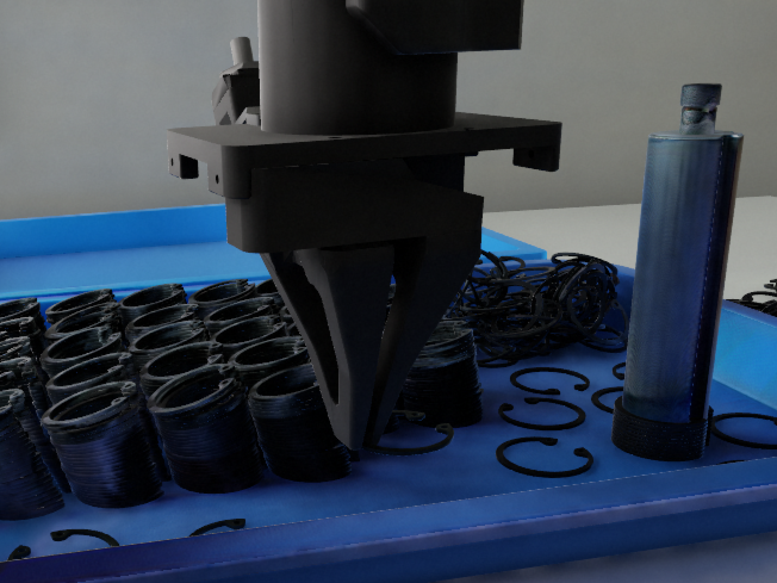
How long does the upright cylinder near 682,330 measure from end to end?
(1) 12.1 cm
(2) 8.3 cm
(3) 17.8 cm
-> 1
